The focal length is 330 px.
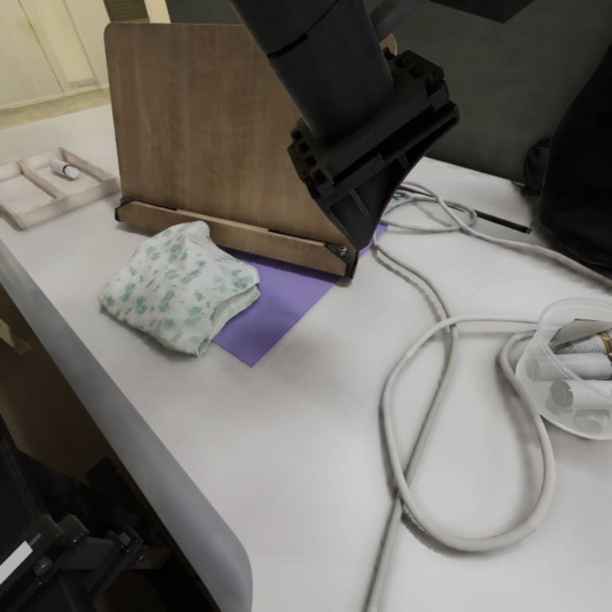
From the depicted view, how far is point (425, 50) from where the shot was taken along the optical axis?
0.62m

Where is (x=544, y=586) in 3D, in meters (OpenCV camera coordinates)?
(0.163, 0.192, 0.222)

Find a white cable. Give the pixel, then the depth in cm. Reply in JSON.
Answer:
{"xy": [428, 421], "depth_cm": 29.6}

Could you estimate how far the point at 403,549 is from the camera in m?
0.24

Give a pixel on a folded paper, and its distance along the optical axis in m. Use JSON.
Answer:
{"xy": [574, 328], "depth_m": 0.312}

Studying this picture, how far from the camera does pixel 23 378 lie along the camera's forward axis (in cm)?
118.8

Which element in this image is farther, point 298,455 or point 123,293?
point 123,293

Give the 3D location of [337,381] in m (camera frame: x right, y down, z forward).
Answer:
(0.033, 0.078, 0.336)

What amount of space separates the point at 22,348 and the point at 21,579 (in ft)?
1.74

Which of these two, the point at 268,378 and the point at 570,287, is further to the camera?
the point at 570,287

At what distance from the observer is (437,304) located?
1.341ft

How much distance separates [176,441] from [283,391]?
10.7 centimetres

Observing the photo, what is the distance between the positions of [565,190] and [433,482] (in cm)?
46.7

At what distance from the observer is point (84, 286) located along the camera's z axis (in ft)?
1.47

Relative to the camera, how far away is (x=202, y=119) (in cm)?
43.4

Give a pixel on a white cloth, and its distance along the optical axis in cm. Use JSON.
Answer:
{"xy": [181, 286], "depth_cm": 37.1}

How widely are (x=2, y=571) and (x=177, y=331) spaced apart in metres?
0.21

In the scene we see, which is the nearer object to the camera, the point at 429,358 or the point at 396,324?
the point at 429,358

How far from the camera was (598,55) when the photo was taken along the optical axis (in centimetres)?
48.0

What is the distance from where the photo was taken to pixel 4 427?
1.018 feet
